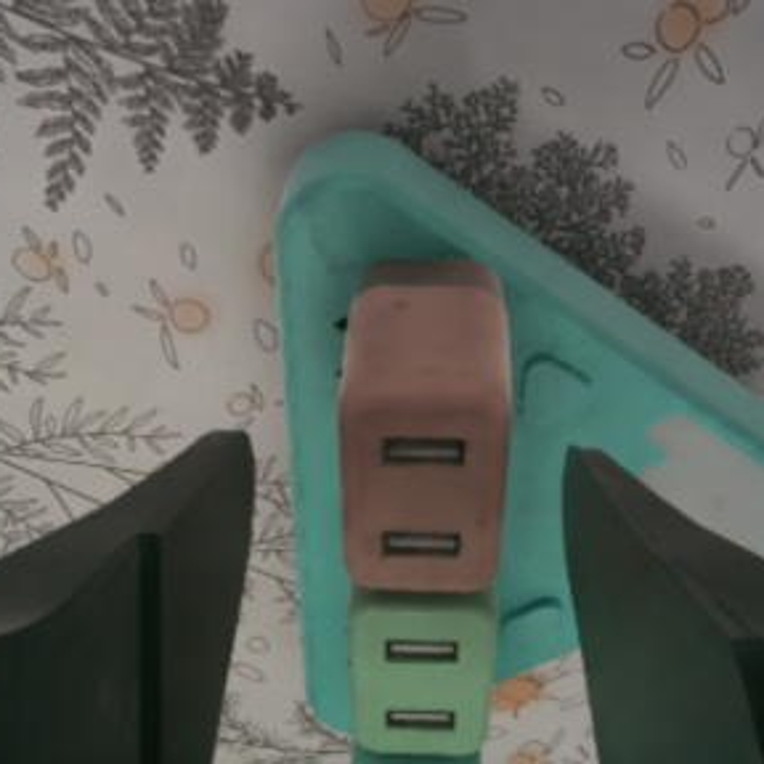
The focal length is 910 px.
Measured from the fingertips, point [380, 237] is 4.2 centimetres away.
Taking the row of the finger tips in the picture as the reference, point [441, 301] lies above it.
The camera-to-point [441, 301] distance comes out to 15.1 centimetres.
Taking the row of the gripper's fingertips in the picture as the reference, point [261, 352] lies above it.
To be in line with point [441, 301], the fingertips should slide 0.6 centimetres right.
